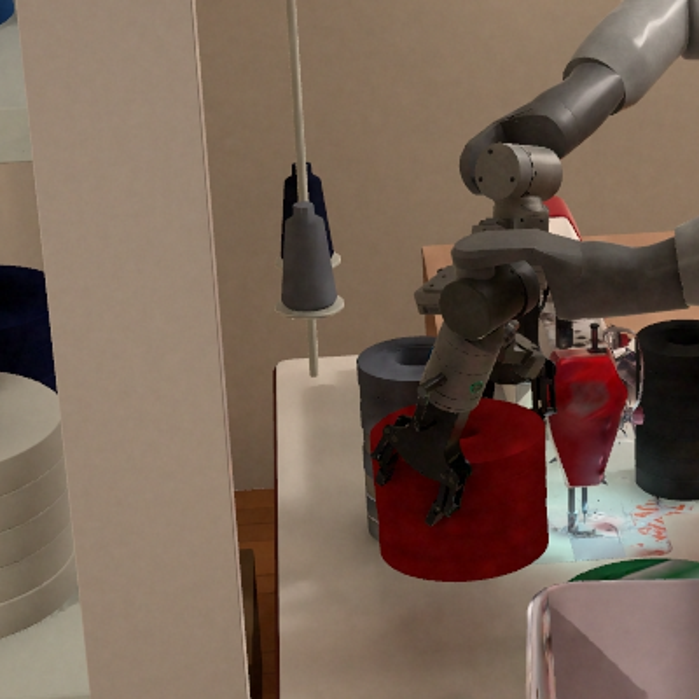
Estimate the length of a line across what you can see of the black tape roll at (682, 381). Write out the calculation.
Physical size ≈ 20.4 cm
Opposite edges: (685, 320), (685, 501)
Size in pixels = 501 - 320 = 181 px
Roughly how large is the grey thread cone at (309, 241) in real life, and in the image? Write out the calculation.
Physical size ≈ 13.1 cm
Opposite edges: (309, 201), (309, 310)
Size in pixels = 310 - 201 = 109 px
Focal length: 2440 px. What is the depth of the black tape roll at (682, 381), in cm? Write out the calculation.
Depth = focal length * physical size / size in pixels = 2440 * 20.4 / 181 = 275.0 cm
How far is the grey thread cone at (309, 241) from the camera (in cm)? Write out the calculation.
Depth = focal length * physical size / size in pixels = 2440 * 13.1 / 109 = 293.2 cm
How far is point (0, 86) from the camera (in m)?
1.419
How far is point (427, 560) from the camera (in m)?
2.355
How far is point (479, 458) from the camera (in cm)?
232.1
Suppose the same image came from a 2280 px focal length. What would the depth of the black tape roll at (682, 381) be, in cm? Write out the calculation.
Depth = focal length * physical size / size in pixels = 2280 * 20.4 / 181 = 257.0 cm
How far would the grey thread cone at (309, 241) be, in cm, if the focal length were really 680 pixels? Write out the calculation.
Depth = focal length * physical size / size in pixels = 680 * 13.1 / 109 = 81.7 cm
